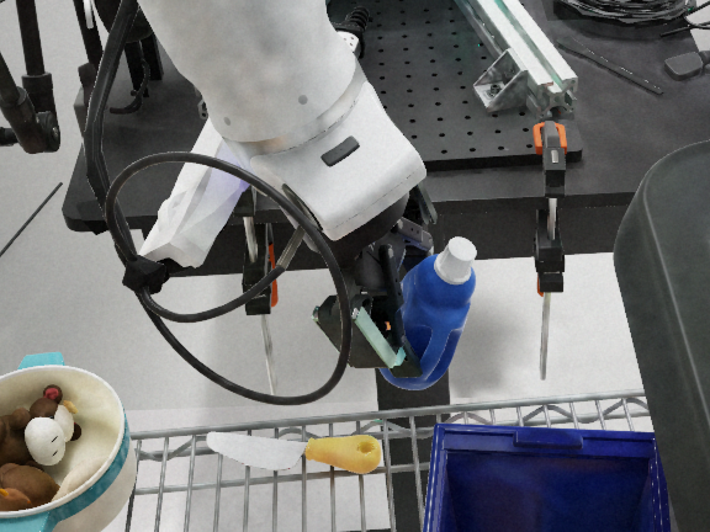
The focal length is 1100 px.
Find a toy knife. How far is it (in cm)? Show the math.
Location: (260, 452)
Opposite edges: (214, 451), (381, 454)
Size in the image = sqrt((381 - 214)^2 + (454 - 451)^2) = 167 px
Physical size: about 12.3 cm
Distance from the camera = focal length * physical size / size in the image = 1100 * 12.3 / 167 = 81.0 cm
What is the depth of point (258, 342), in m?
1.89
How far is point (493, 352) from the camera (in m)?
1.87
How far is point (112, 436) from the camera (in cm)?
80.0
